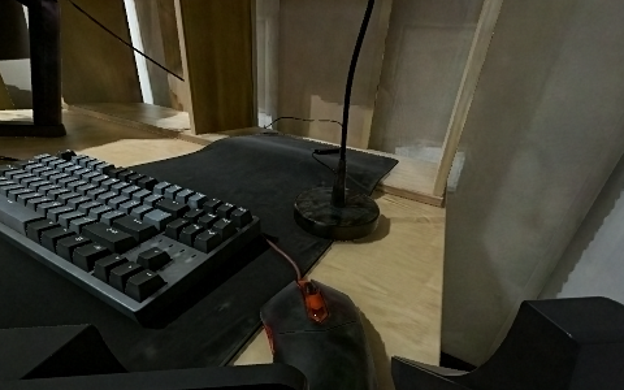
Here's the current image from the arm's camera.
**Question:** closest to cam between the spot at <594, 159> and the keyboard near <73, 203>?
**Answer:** the keyboard near <73, 203>

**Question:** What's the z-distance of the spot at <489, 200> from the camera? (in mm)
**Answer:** ~618mm

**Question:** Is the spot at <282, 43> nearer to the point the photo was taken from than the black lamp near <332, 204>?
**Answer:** no

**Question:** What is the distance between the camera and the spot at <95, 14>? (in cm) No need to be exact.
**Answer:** ~92cm

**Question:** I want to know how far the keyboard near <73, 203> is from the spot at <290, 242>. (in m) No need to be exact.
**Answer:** ~0.23m

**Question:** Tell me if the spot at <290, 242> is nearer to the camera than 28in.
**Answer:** yes

